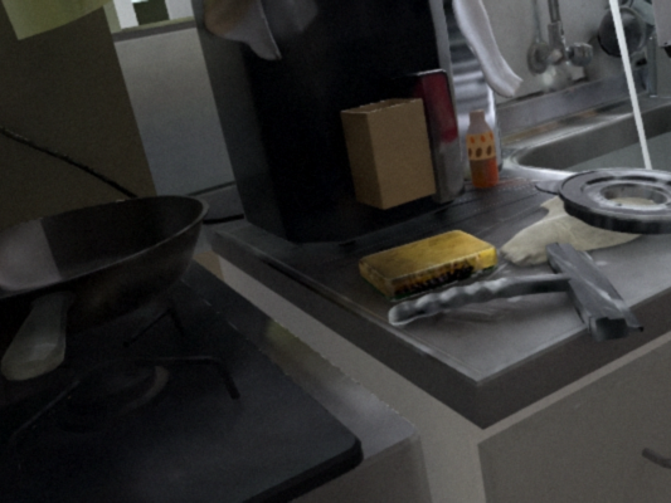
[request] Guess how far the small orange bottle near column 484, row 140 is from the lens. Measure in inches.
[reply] 30.8 inches.
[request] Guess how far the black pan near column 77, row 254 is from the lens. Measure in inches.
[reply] 28.7 inches.
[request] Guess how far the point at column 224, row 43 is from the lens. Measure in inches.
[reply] 26.7 inches.
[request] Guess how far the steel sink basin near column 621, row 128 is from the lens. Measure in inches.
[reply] 40.1 inches.
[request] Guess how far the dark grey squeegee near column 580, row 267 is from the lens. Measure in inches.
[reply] 19.4 inches.
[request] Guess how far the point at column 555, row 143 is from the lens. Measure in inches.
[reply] 38.0 inches.
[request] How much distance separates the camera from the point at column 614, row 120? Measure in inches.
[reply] 40.1 inches.
